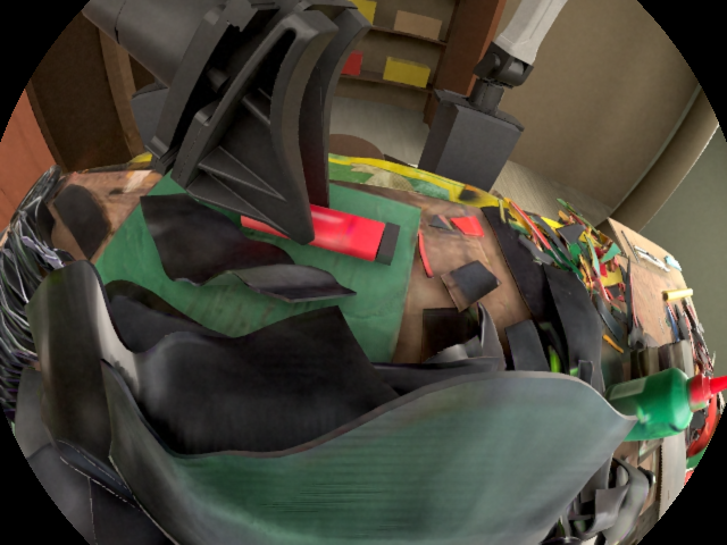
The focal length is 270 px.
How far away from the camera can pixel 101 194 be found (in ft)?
0.557

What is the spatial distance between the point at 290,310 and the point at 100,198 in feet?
0.818

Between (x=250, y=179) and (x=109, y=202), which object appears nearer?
(x=250, y=179)

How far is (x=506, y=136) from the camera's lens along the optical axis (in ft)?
1.371

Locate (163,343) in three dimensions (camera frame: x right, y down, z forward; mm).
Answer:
(-65, 23, 67)

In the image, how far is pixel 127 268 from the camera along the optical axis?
0.430 feet

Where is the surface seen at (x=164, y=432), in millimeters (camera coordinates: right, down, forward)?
(-68, 55, 61)

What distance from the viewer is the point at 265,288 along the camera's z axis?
12.0 centimetres

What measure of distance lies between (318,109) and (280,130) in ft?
0.153

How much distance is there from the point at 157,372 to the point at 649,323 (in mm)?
454

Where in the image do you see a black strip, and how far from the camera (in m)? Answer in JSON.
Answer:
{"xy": [207, 239], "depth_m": 0.147}

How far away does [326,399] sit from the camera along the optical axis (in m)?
0.075

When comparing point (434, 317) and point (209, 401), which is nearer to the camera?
point (209, 401)

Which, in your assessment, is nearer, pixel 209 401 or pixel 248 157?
pixel 209 401

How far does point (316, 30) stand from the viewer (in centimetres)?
4.8

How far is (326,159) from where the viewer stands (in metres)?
0.139

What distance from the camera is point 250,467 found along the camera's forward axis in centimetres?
3.9

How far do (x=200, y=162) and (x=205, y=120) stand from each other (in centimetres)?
2.5
